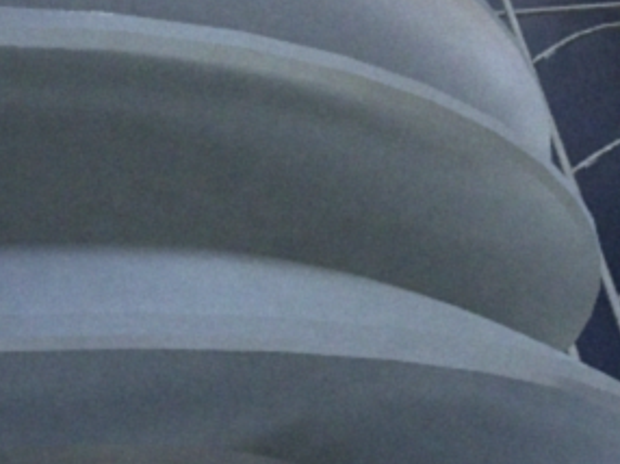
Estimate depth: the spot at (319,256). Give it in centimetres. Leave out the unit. 17.3
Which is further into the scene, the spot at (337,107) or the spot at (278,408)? spot at (278,408)
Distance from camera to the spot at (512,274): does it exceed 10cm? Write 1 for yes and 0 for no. 1
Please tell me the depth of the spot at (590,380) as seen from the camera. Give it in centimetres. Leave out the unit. 8.5
